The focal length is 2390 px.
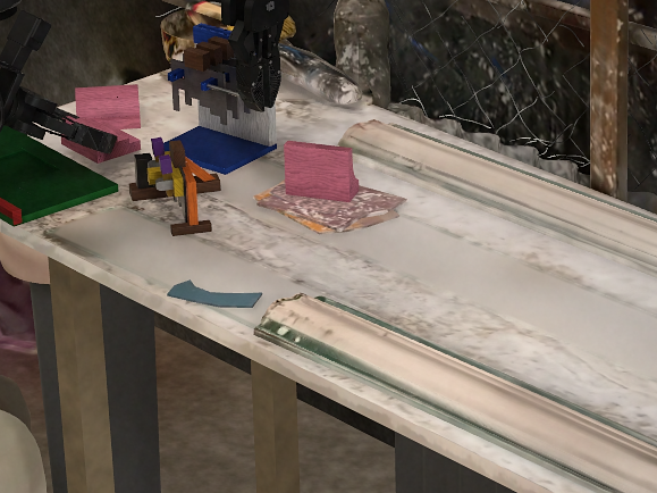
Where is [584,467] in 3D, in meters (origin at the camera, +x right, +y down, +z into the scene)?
(0.270, 0.233, 2.514)

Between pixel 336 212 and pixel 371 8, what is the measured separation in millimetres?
442

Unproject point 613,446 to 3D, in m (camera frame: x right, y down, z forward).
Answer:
(0.301, 0.212, 2.523)

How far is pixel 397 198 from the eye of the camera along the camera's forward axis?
3.148 m

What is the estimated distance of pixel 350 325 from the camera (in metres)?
2.792

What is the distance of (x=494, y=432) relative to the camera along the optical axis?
2.594 metres

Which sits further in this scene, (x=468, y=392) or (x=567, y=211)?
(x=567, y=211)

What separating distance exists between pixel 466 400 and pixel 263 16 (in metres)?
0.686

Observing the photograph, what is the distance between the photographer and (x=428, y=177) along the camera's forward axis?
3199 millimetres

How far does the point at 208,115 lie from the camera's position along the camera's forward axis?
11.033 feet

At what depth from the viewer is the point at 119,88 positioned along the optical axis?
3438 mm

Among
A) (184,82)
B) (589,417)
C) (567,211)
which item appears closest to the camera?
(589,417)

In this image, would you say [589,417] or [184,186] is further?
[184,186]

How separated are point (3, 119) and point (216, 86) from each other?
0.287m

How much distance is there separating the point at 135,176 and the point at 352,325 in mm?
517

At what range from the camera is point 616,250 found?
117.59 inches

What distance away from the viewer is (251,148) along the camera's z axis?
10.843 feet

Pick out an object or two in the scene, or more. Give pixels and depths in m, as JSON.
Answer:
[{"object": "crushed bottles", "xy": [323, 84], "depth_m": 3.437}, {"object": "white molding", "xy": [595, 462], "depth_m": 2.512}, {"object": "step knife", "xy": [195, 64], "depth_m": 3.233}, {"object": "pink curved block", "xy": [302, 170], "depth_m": 3.143}]
